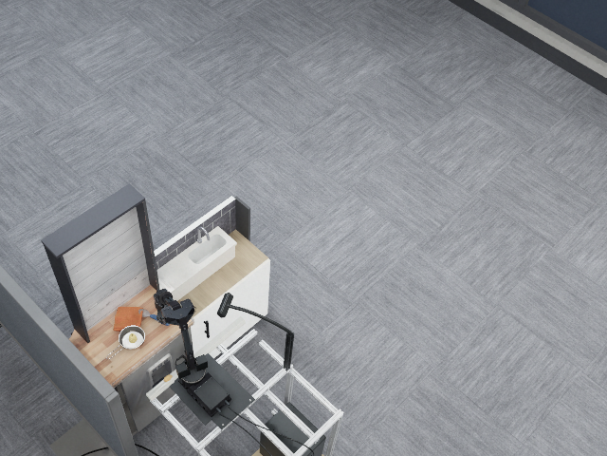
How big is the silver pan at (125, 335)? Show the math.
Physical span ≈ 9.6 cm
Opposite edges: (118, 338), (145, 338)
Span in the image = 145 − 118 = 27 px
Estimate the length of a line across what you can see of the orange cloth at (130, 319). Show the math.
Physical span ≈ 9.8 cm
Opposite edges: (114, 319), (141, 319)
Span in the image = 141 − 114 = 27 px
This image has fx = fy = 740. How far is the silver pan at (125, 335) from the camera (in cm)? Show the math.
Distance = focal length × physical span / span in the image = 740 × 9.6 / 27 = 263.1 cm
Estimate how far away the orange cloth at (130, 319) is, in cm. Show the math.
Distance = focal length × physical span / span in the image = 740 × 9.8 / 27 = 268.6 cm
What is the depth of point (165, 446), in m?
3.14
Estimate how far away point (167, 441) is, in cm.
315.6
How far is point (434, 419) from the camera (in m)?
3.29
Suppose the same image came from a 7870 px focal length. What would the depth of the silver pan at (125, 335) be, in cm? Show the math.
Distance = focal length × physical span / span in the image = 7870 × 9.6 / 27 = 2798.2 cm
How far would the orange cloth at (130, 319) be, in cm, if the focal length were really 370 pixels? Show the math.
Distance = focal length × physical span / span in the image = 370 × 9.8 / 27 = 134.3 cm
